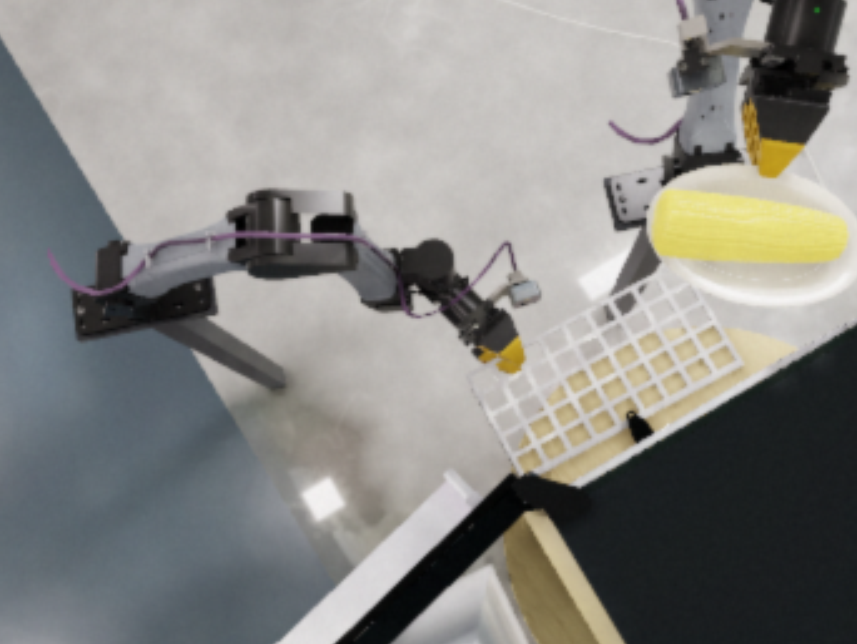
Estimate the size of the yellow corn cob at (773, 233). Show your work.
Actual size ≈ 15.8 cm
Edge pixels: (651, 220), (846, 242)
Size in pixels = √((846 - 651)² + (242 - 220)²) = 196 px
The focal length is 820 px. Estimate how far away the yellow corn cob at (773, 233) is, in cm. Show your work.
Distance = focal length · actual size / size in pixels = 820 · 15.8 / 196 = 66.1 cm
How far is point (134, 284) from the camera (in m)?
1.03
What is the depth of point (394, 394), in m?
1.89
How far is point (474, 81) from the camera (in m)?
2.00
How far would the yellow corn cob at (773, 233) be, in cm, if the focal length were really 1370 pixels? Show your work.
Distance = focal length · actual size / size in pixels = 1370 · 15.8 / 196 = 110.4 cm
